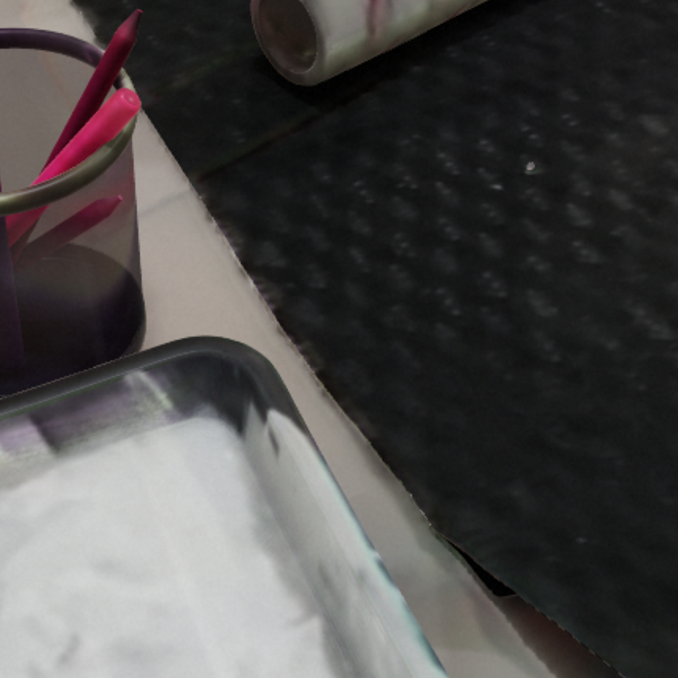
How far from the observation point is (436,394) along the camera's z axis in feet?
1.402

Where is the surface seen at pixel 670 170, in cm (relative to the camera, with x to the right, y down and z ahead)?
(13.3, -6.7, 51.3)

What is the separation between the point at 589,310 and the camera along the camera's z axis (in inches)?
18.00

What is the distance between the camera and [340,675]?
1.046 feet

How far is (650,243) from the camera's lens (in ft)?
1.583

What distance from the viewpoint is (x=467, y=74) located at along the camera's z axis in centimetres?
55.7

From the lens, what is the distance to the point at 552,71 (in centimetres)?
55.9

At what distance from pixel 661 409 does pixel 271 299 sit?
144 millimetres

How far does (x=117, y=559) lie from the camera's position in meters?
0.341

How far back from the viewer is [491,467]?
0.406 meters

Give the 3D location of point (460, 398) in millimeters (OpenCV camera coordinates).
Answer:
(42, 21, 426)

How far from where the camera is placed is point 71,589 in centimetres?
33.2

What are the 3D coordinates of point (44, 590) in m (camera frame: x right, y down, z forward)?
(-0.083, 0.071, 0.331)
